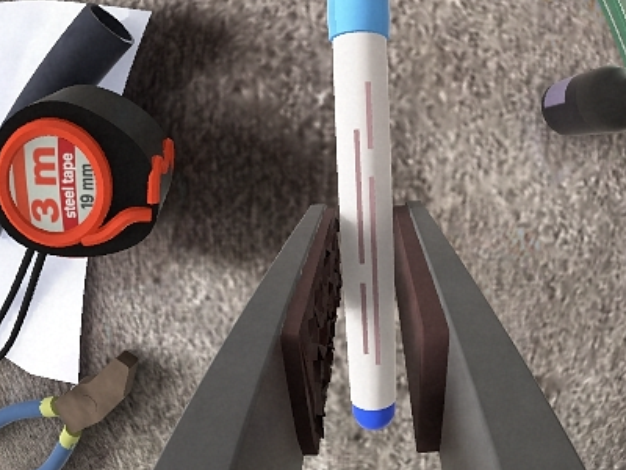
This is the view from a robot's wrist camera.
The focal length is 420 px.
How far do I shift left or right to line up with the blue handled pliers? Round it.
0.15m left or so.
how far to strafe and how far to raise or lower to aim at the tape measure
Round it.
Just 0.11m left and 0.03m up.
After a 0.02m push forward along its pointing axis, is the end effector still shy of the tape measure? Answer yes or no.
Yes
